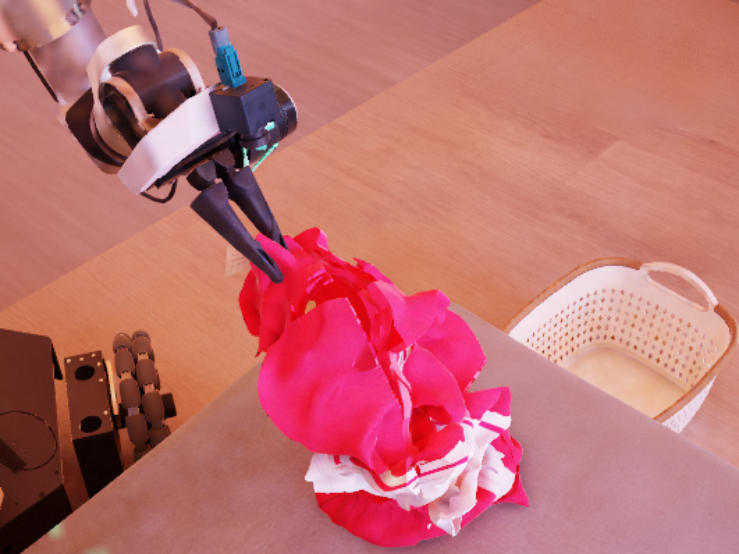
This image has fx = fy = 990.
In the comparison between the beige basket @ [663, 386] and the spot at [324, 251], the closer to the camera is the spot at [324, 251].
Of the red garment @ [382, 362] and the spot at [483, 230], the more remote from the camera is the spot at [483, 230].
The distance from the camera to the spot at [281, 338] is 0.66 meters.
